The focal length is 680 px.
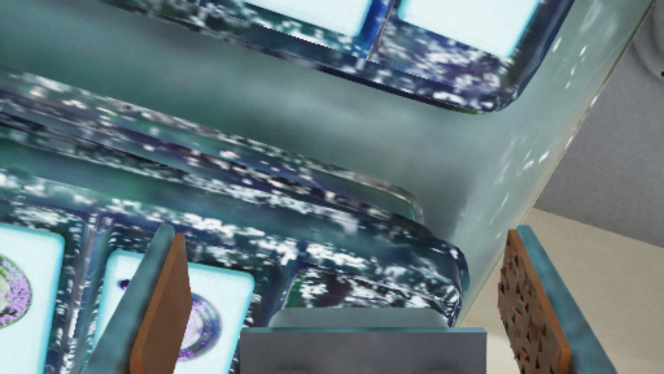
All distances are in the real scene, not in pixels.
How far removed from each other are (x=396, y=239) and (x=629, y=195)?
653 millimetres

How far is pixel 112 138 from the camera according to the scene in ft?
0.922

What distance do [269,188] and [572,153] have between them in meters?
0.584

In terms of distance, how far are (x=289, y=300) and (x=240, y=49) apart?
0.361 ft

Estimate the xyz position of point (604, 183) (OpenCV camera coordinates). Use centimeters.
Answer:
(32.7, -0.4, 81.9)

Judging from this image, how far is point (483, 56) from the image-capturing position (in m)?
0.304

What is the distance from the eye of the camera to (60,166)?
0.236 metres

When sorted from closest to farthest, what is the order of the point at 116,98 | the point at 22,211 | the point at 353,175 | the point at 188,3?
the point at 22,211 < the point at 188,3 < the point at 116,98 < the point at 353,175

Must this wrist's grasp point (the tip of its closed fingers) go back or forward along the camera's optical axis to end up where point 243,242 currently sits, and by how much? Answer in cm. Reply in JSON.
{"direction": "forward", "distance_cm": 6.2}

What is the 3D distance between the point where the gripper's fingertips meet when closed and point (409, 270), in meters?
0.081

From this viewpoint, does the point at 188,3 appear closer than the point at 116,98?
Yes

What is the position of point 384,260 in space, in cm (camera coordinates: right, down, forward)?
(2.0, 2.8, 26.0)

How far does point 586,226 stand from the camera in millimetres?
983

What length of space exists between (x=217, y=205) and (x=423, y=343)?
18.2 cm

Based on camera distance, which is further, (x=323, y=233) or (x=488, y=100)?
(x=488, y=100)

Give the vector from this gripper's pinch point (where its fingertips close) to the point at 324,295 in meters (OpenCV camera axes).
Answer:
(-0.006, 0.022, 0.091)

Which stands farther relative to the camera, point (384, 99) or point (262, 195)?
point (384, 99)

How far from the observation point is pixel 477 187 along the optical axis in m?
0.345

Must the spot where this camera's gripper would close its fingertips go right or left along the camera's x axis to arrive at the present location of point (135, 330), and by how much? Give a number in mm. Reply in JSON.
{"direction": "left", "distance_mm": 45}

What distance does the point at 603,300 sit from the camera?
2.631 ft

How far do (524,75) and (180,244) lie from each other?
0.186 metres

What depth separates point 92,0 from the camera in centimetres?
28.2

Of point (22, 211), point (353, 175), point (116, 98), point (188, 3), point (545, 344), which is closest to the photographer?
point (545, 344)

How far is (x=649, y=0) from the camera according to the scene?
30.6cm

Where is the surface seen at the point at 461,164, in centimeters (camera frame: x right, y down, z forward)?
(6.4, -1.1, 33.8)

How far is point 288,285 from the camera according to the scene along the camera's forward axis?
0.852 ft

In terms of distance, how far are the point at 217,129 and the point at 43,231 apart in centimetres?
9.5
